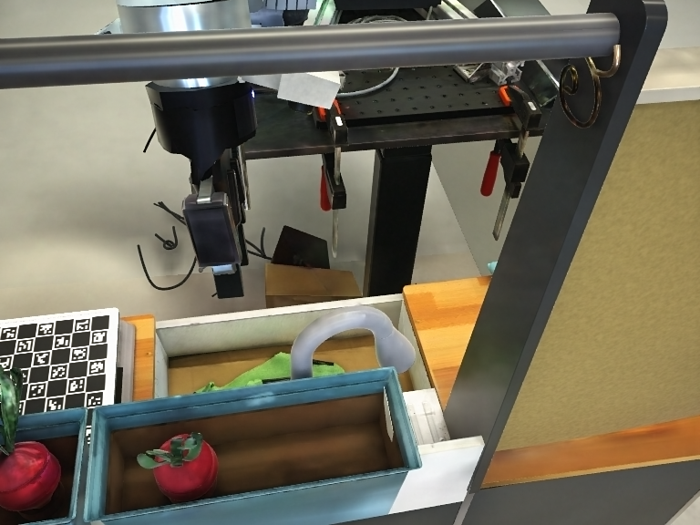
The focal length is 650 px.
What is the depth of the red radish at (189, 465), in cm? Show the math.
Real size: about 5.1 cm
Edge pixels: (156, 482), (215, 453)
Size in pixels = sqrt((215 - 156)^2 + (482 - 453)^2) = 66 px
Distance = focal length * real size / size in pixels = 650 * 5.1 / 66 = 50.2 cm
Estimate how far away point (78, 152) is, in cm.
194.1
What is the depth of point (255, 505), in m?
0.532
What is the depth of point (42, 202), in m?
1.785
